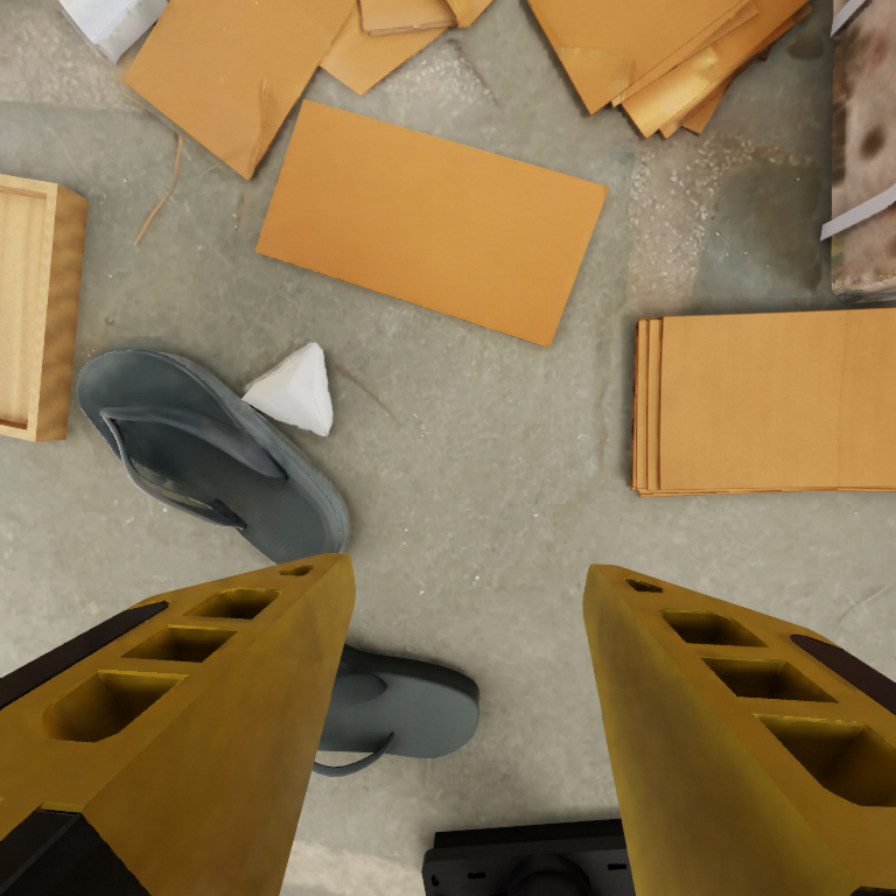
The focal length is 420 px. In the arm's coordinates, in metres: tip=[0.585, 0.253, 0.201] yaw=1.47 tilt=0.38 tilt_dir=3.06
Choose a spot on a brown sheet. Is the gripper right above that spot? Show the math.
Brown sheet: at (509, 281)
Where the gripper would land: (479, 457)
Gap right in the picture ≈ 0.019 m
Gap up in the picture ≈ 0.134 m
Picture right, in the arm's axes = (cos(yaw), sin(yaw)) = (cos(1.47), sin(1.47)) = (0.101, 0.995)
Picture up, in the arm's axes = (-sin(yaw), cos(yaw)) = (-0.995, 0.101)
Move = gap right · picture right + gap up · picture up = 0.019 · (0.101, 0.995) + 0.134 · (-0.995, 0.101) = (-0.131, 0.032) m
Target = tip + move = (0.585, 0.253) + (-0.131, 0.032) = (0.454, 0.285) m
Distance to move = √((-0.131)² + 0.032²) = 0.135 m
Lined up (within 0.02 m)? 0.135 ≥ 0.02, so no
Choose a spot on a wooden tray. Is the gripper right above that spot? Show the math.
Wooden tray: at (42, 421)
Where the gripper would land: (479, 457)
Gap right in the picture ≈ -0.355 m
Gap up in the picture ≈ 0.022 m
Picture right, in the arm's axes = (cos(yaw), sin(yaw)) = (cos(1.47), sin(1.47)) = (0.101, 0.995)
Picture up, in the arm's axes = (-sin(yaw), cos(yaw)) = (-0.995, 0.101)
Move = gap right · picture right + gap up · picture up = -0.355 · (0.101, 0.995) + 0.022 · (-0.995, 0.101) = (-0.058, -0.351) m
Target = tip + move = (0.585, 0.253) + (-0.058, -0.351) = (0.527, -0.098) m
Distance to move = √((-0.058)² + (-0.351)²) = 0.356 m
Lined up (within 0.02 m)? 0.356 ≥ 0.02, so no
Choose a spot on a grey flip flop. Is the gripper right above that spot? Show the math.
Grey flip flop: at (167, 401)
Where the gripper would land: (479, 457)
Gap right in the picture ≈ -0.241 m
Gap up in the picture ≈ 0.040 m
Picture right, in the arm's axes = (cos(yaw), sin(yaw)) = (cos(1.47), sin(1.47)) = (0.101, 0.995)
Picture up, in the arm's axes = (-sin(yaw), cos(yaw)) = (-0.995, 0.101)
Move = gap right · picture right + gap up · picture up = -0.241 · (0.101, 0.995) + 0.040 · (-0.995, 0.101) = (-0.064, -0.236) m
Target = tip + move = (0.585, 0.253) + (-0.064, -0.236) = (0.521, 0.017) m
Distance to move = √((-0.064)² + (-0.236)²) = 0.245 m
Lined up (within 0.02 m)? 0.245 ≥ 0.02, so no
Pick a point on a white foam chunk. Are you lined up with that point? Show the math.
White foam chunk: at (303, 383)
Where the gripper would land: (479, 457)
Gap right in the picture ≈ -0.129 m
Gap up in the picture ≈ 0.055 m
Picture right, in the arm's axes = (cos(yaw), sin(yaw)) = (cos(1.47), sin(1.47)) = (0.101, 0.995)
Picture up, in the arm's axes = (-sin(yaw), cos(yaw)) = (-0.995, 0.101)
Move = gap right · picture right + gap up · picture up = -0.129 · (0.101, 0.995) + 0.055 · (-0.995, 0.101) = (-0.068, -0.123) m
Target = tip + move = (0.585, 0.253) + (-0.068, -0.123) = (0.517, 0.130) m
Distance to move = √((-0.068)² + (-0.123)²) = 0.141 m
Lined up (within 0.02 m)? 0.141 ≥ 0.02, so no
